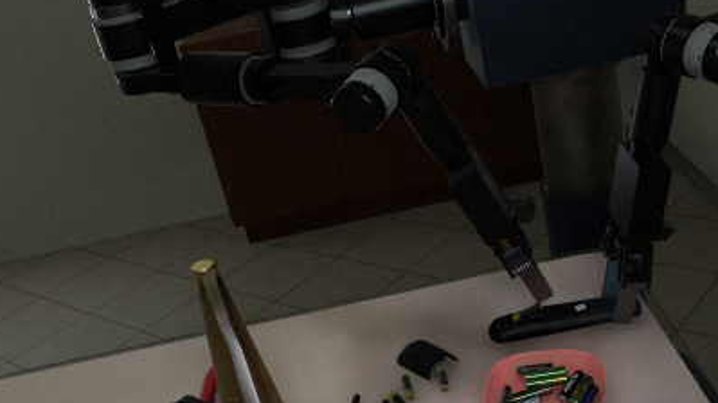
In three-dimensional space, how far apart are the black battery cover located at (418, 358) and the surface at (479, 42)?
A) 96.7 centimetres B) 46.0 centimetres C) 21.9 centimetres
B
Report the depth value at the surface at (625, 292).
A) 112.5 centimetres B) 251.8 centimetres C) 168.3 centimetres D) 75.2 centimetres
A
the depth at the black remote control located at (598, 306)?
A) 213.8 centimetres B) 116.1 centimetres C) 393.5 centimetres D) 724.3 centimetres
B
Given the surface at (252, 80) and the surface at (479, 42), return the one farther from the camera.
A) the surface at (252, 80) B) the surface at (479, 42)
B
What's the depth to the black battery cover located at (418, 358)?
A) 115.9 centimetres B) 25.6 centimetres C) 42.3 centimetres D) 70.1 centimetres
A
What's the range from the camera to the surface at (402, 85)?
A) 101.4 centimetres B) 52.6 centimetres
A
